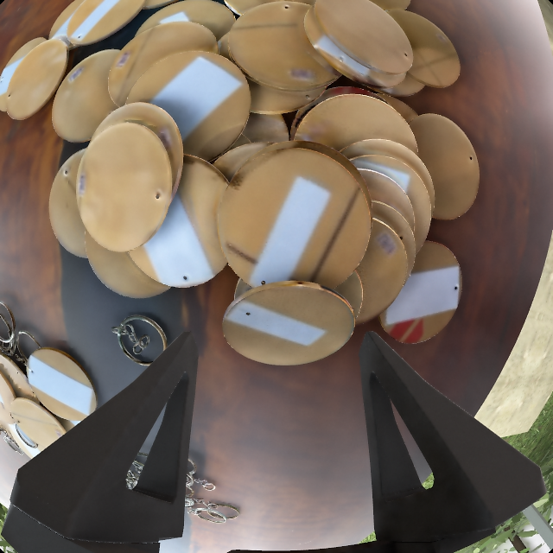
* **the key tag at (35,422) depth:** 4.3 inches
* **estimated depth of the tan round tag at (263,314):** 3.7 inches
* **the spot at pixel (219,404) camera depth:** 4.8 inches
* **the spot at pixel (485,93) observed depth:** 3.7 inches
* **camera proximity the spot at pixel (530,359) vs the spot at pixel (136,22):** the spot at pixel (136,22)
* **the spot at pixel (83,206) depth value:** 3.5 inches
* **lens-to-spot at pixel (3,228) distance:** 3.7 inches
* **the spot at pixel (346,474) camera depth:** 5.6 inches
